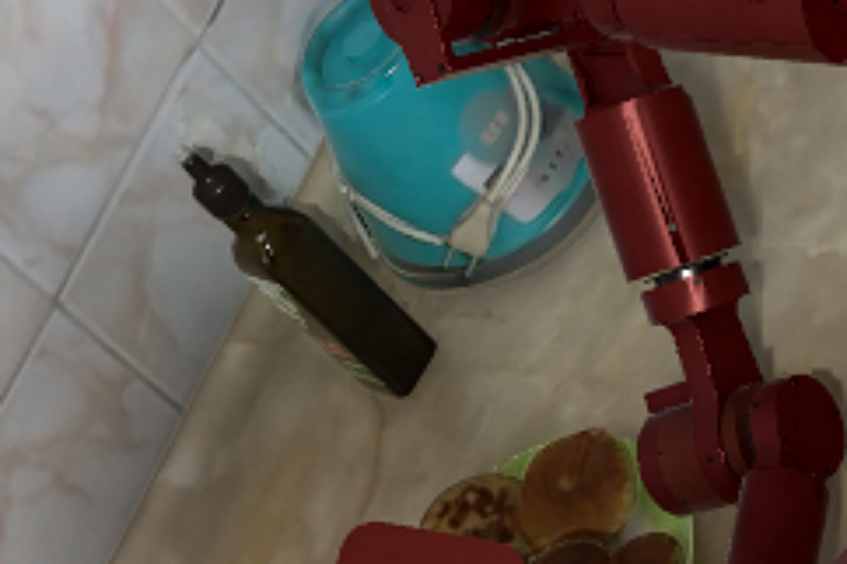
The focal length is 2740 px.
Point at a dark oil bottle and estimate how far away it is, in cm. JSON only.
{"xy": [386, 352], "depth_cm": 175.8}
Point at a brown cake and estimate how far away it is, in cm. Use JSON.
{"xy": [554, 506], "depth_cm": 161.5}
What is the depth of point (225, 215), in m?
1.676
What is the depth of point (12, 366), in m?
1.702
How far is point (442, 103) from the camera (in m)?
1.737
